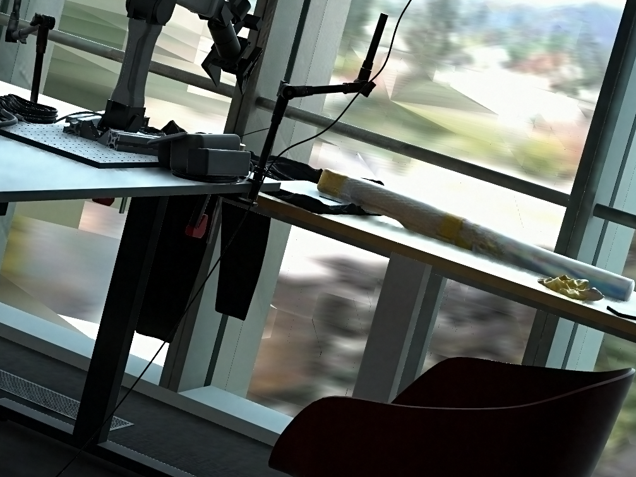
The spot at 2,167 lies at roughly 3.4 m from the camera.
Seen from the camera, the long white roll @ 424,213 lies at a depth of 4.4 m.
The distance between the lens and the yellow wrapper @ 559,285 is 4.1 m.
The estimated depth of the spot at 57,364 from the camera is 5.2 m.
Taking the dark grey rounded box @ 191,153 as the reference, the spot at 256,230 is farther away by 1.0 m.
Looking through the camera, the spot at 631,87 is about 4.5 m away.
The z-distance from the camera to the spot at 468,229 is 4.3 m.
